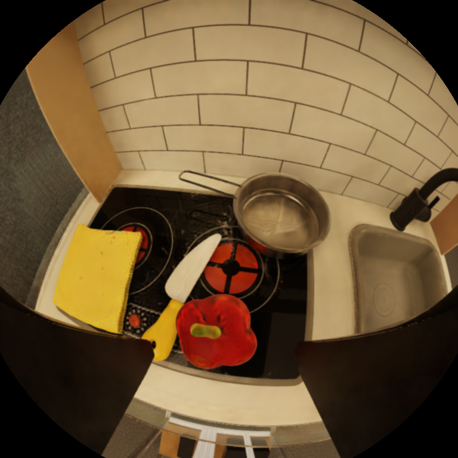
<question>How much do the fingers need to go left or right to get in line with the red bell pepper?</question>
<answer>3 millimetres left</answer>
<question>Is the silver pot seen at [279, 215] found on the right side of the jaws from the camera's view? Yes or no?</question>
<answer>yes</answer>
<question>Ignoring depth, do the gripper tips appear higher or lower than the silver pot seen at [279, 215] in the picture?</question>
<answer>lower</answer>
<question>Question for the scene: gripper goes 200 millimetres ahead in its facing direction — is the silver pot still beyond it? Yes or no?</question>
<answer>no</answer>
